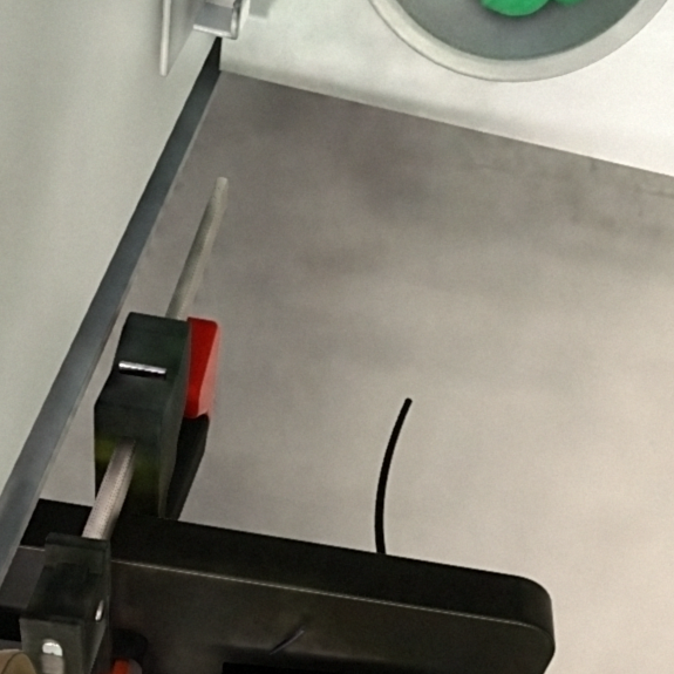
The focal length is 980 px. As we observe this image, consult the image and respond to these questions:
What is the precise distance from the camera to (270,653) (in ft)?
1.153

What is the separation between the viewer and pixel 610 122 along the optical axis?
0.496 metres

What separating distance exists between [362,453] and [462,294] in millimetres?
289

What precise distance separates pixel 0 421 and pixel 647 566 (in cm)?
129.2

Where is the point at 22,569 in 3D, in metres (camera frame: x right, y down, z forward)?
(-0.102, 0.077, 0.333)

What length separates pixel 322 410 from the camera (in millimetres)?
1251

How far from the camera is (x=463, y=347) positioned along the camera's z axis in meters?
1.164

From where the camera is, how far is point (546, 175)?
1011mm

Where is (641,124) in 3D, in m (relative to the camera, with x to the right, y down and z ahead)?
(0.158, -0.109, 0.495)

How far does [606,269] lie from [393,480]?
428 mm

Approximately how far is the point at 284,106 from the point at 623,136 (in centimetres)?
55.0

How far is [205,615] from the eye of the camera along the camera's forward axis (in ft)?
1.118

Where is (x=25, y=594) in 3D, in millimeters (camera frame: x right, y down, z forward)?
(-104, 88, 342)

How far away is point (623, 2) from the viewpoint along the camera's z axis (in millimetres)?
462

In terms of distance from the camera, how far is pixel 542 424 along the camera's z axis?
1.229m

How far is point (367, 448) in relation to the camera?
1.285 metres
